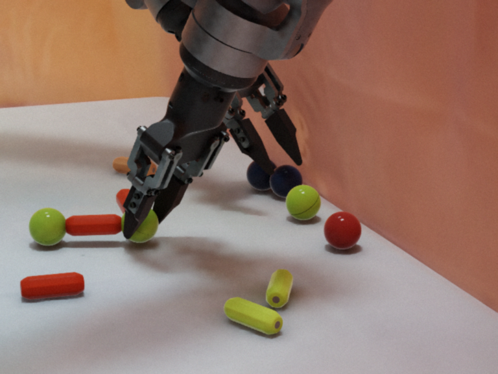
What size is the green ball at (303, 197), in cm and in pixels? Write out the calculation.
True span ≈ 3.4 cm
Endpoints: (303, 185), (303, 220)
Span in the image = 220 − 185 = 35 px
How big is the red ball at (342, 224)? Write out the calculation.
True span ≈ 3.4 cm
Endpoints: (342, 211), (342, 249)
Span in the image = 249 − 211 = 38 px
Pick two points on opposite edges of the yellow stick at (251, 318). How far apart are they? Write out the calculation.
True span ≈ 1.8 cm
Endpoints: (248, 327), (257, 304)
Span in the image = √((257 − 248)² + (327 − 304)²) = 25 px
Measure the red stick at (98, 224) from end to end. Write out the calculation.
True span ≈ 5.0 cm
Endpoints: (65, 226), (121, 224)
Span in the image = √((121 − 65)² + (226 − 224)²) = 56 px
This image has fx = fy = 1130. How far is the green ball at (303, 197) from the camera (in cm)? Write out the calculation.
Distance from the camera = focal length × true span / span in the image = 1130 × 3.4 / 35 = 109.8 cm
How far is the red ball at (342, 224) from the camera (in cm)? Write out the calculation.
Distance from the camera = focal length × true span / span in the image = 1130 × 3.4 / 38 = 101.1 cm
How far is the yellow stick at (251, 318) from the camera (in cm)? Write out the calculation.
Distance from the camera = focal length × true span / span in the image = 1130 × 1.8 / 25 = 81.4 cm
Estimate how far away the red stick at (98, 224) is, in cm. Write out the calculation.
Distance from the camera = focal length × true span / span in the image = 1130 × 5.0 / 56 = 100.9 cm
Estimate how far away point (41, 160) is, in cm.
130.8
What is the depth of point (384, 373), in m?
0.800
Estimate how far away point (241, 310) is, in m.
0.867
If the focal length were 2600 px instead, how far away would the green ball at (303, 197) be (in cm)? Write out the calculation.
Distance from the camera = focal length × true span / span in the image = 2600 × 3.4 / 35 = 252.6 cm
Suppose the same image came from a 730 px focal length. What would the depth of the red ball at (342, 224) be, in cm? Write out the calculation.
Distance from the camera = focal length × true span / span in the image = 730 × 3.4 / 38 = 65.3 cm
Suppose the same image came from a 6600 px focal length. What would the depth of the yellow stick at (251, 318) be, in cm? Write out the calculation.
Distance from the camera = focal length × true span / span in the image = 6600 × 1.8 / 25 = 475.2 cm
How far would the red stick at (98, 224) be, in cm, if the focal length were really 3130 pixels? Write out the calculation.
Distance from the camera = focal length × true span / span in the image = 3130 × 5.0 / 56 = 279.5 cm
